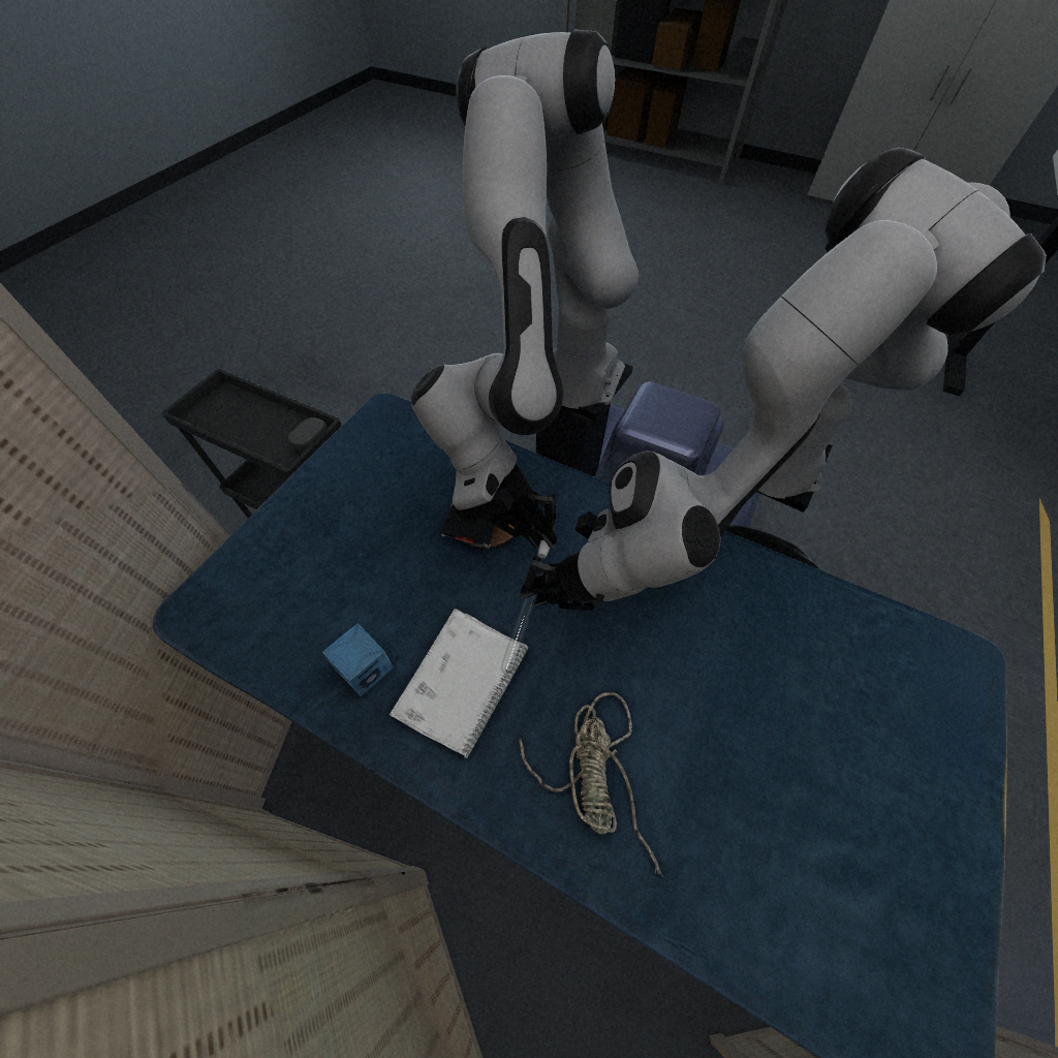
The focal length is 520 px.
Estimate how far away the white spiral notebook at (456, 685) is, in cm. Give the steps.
Actual span ≈ 20.9 cm
Edges: (427, 737), (490, 627)
Span in pixels = √((490 - 427)² + (737 - 627)²) = 127 px
Depth = focal length · actual span / span in pixels = 520 · 20.9 / 127 = 85.6 cm
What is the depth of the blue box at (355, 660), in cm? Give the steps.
Actual span ≈ 8.0 cm
Edges: (340, 675), (376, 642)
Span in pixels = √((376 - 340)² + (675 - 642)²) = 49 px
Depth = focal length · actual span / span in pixels = 520 · 8.0 / 49 = 84.9 cm
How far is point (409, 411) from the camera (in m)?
1.249
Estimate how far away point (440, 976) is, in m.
1.084
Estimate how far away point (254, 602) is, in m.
0.969
